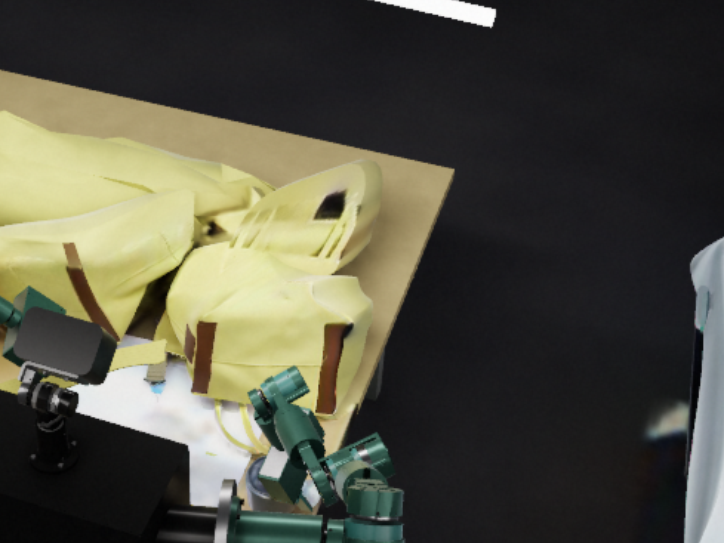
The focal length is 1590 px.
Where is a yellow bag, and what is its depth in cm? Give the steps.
Pixel: (283, 275)
Endpoints: (182, 265), (369, 325)
Size in pixels = √((369 − 182)² + (325 − 265)²) = 196 px
Real size ≈ 39.8 cm
Distance from the camera = focal length × real size ÷ size in pixels = 1590 × 39.8 ÷ 196 = 322.9 cm
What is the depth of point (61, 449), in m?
2.08
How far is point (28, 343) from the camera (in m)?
2.02
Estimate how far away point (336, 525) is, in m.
2.11
